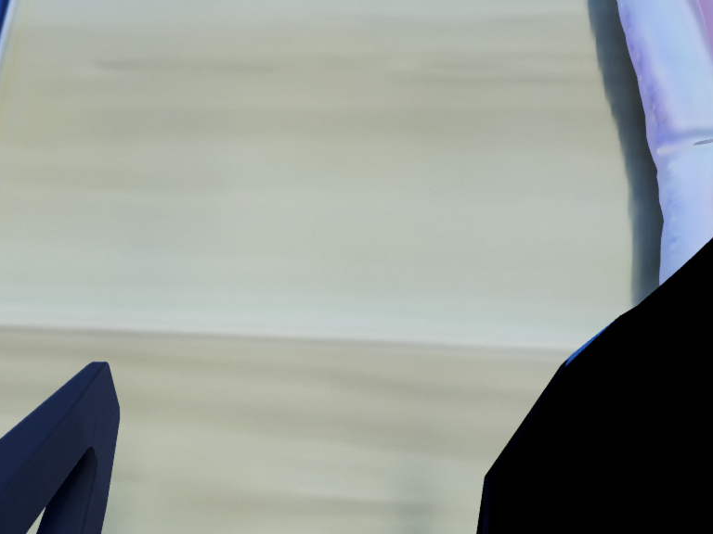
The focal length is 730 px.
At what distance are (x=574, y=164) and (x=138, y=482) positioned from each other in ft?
0.713

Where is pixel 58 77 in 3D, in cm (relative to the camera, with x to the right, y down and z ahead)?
(-14.2, -9.1, 34.5)

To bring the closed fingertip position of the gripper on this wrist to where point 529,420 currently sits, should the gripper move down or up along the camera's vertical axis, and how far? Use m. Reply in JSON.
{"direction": "up", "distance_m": 0.018}

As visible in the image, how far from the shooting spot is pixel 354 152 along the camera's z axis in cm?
32.0

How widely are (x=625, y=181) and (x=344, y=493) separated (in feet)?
0.554

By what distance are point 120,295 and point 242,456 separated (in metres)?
0.087

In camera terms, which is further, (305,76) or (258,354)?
(305,76)

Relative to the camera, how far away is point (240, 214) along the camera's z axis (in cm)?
31.4

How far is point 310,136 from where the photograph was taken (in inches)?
12.76

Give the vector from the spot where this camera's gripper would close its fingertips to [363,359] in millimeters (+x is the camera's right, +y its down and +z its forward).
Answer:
(-3, 15, 155)

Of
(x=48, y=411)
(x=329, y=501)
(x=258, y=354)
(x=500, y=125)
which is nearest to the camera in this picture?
(x=48, y=411)

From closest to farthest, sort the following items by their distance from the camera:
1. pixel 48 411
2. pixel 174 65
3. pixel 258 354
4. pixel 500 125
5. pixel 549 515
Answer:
pixel 549 515 < pixel 48 411 < pixel 258 354 < pixel 500 125 < pixel 174 65

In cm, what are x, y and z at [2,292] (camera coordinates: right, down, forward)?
(-15.3, 1.1, 31.0)

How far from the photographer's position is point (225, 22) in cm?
34.9

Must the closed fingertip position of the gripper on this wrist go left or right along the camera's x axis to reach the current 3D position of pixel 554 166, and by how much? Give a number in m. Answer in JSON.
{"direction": "right", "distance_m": 0.077}

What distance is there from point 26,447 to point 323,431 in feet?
0.621

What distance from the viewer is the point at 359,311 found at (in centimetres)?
29.6

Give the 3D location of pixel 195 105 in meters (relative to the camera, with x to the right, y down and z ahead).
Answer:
(-0.074, -0.074, 0.334)

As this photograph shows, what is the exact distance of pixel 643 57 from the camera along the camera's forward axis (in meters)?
0.293

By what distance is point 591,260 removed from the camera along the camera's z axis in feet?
0.970

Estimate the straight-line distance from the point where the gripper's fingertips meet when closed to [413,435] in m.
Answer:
0.151

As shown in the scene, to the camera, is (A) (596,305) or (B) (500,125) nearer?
(A) (596,305)

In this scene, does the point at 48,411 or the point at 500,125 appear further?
the point at 500,125

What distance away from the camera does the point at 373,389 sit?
284 mm

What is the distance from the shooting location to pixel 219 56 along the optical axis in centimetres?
34.2

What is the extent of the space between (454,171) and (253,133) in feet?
0.297
